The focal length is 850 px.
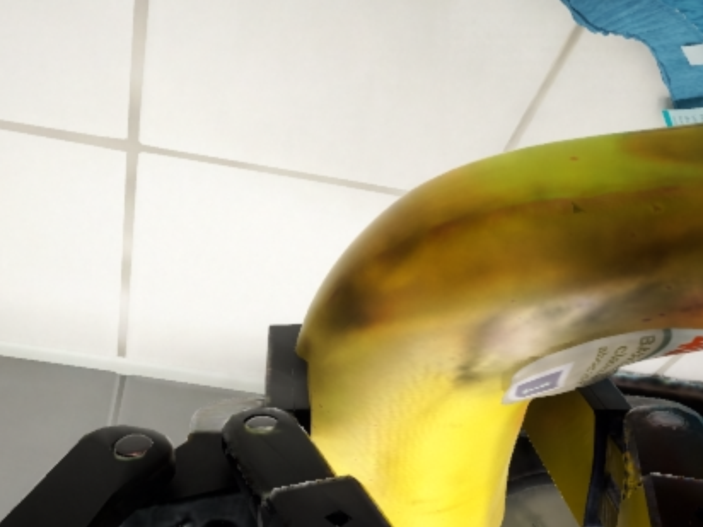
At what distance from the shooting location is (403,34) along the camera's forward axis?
0.736 ft

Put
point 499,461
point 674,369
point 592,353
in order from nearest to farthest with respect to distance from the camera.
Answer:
point 592,353, point 499,461, point 674,369

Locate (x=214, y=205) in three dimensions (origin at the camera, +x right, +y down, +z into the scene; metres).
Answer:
(-0.046, -0.019, 0.282)

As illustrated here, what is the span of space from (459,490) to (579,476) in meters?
0.03

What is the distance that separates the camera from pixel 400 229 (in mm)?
129

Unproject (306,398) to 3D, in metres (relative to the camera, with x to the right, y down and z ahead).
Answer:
(-0.007, 0.021, 0.136)

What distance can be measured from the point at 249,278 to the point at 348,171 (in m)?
0.07

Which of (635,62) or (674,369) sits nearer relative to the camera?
(635,62)

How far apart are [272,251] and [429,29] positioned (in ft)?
0.36

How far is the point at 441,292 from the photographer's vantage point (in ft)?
0.41

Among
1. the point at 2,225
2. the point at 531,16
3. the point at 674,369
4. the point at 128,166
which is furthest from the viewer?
the point at 674,369

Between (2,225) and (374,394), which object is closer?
(374,394)

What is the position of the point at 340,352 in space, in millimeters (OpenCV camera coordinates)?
(-2, 15, 142)

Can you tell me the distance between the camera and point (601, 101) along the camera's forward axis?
24.3 centimetres

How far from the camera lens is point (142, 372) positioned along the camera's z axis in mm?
371

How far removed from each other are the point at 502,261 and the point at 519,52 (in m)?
0.12

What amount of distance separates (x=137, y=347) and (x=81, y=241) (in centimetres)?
7.5

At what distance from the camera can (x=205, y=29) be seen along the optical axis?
0.22m

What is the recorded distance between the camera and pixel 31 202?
28.2cm

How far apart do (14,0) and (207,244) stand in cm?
11.1

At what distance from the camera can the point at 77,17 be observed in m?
0.22

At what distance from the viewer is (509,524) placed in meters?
0.33

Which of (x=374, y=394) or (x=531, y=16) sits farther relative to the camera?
(x=531, y=16)
